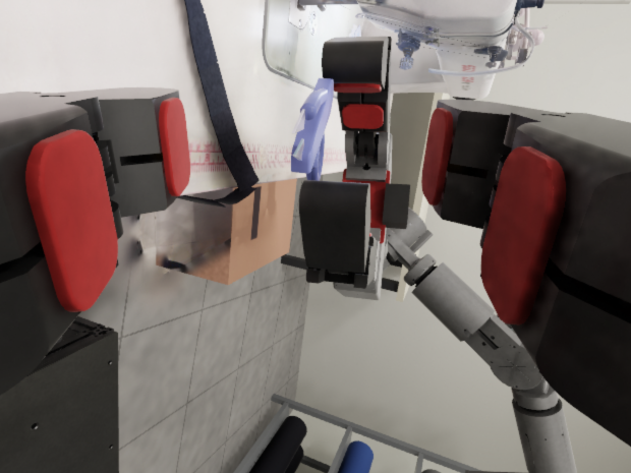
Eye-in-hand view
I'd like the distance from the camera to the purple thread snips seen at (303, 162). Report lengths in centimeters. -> ~17.9 cm
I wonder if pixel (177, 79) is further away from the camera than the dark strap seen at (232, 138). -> no
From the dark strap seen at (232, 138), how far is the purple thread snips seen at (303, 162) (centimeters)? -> ~17.6 cm
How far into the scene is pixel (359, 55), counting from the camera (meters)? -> ~0.234 m
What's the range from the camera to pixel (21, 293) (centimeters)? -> ~6.2 cm
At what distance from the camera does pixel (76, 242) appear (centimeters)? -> ~7.3 cm
